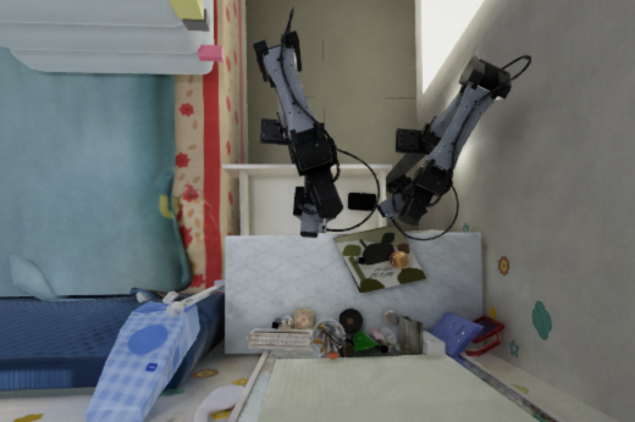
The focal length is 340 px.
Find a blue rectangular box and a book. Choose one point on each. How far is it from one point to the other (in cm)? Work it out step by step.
Blue rectangular box: at (448, 334), depth ≈ 106.9 cm
Book: at (381, 273), depth ≈ 113.1 cm
Offset in the image plane ≈ 28.0 cm
Depth offset = 113.1 - 106.9 = 6.2 cm
Total distance = √(offset in the image plane² + depth offset²) = √(28.0² + 6.2²) = 28.7 cm
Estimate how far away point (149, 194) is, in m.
1.27
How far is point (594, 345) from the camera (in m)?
0.71
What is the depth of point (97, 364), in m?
0.85
